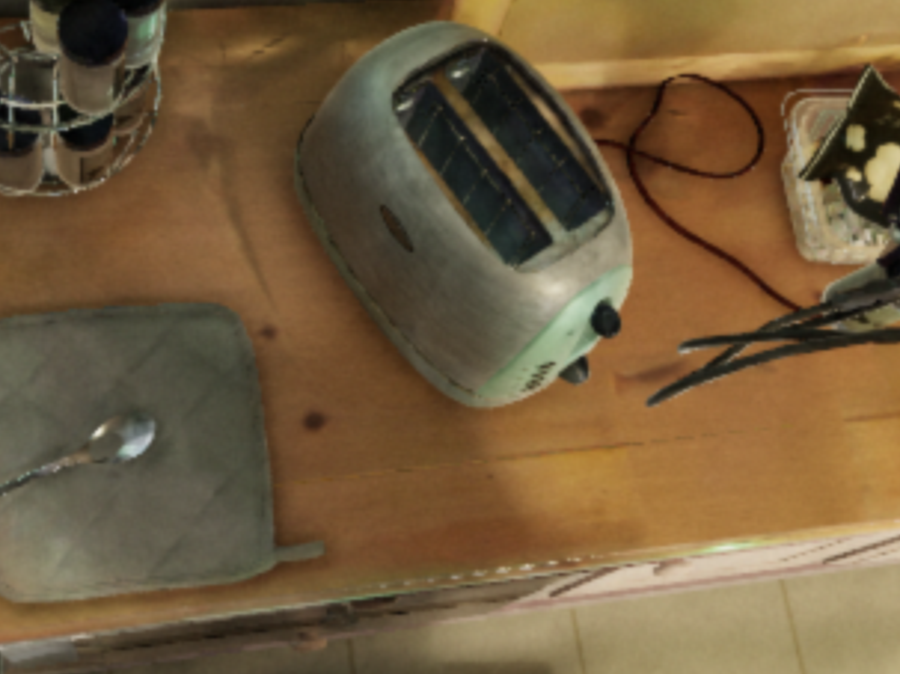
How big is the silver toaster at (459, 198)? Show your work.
Physical size ≈ 28.7 cm
Edge pixels: (359, 57), (587, 377)
Size in the image = √((587 - 359)² + (377 - 57)²) = 393 px
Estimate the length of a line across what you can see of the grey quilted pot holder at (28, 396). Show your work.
Physical size ≈ 21.2 cm
Edge pixels: (126, 305), (156, 590)
Size in the image = √((156 - 126)² + (590 - 305)²) = 287 px
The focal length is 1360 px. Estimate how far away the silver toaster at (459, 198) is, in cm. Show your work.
Depth = focal length · physical size / size in the image = 1360 · 28.7 / 393 = 99.3 cm
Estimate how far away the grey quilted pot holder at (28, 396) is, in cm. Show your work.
Depth = focal length · physical size / size in the image = 1360 · 21.2 / 287 = 100.5 cm
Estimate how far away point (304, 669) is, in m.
1.815
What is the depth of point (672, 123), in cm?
116.5
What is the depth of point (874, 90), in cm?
110.4
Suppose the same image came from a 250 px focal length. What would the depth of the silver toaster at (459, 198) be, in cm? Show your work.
Depth = focal length · physical size / size in the image = 250 · 28.7 / 393 = 18.3 cm
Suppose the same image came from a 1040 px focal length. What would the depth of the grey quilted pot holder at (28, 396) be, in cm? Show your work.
Depth = focal length · physical size / size in the image = 1040 · 21.2 / 287 = 76.8 cm
